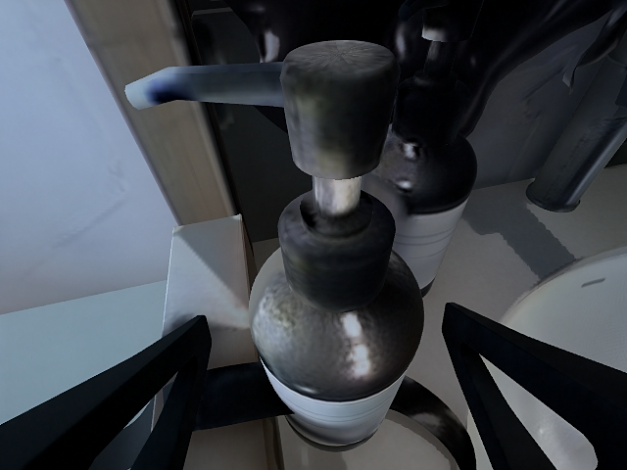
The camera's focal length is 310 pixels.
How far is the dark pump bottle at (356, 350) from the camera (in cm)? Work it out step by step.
True span: about 4.8 cm
Edges: (256, 349), (416, 351)
Span in pixels = sqrt((416 - 256)^2 + (351 - 349)^2) = 160 px
Depth = focal length * true span / span in pixels = 310 * 4.8 / 160 = 9.3 cm
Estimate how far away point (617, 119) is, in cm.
21.2
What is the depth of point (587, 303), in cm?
28.4
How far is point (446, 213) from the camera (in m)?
0.15
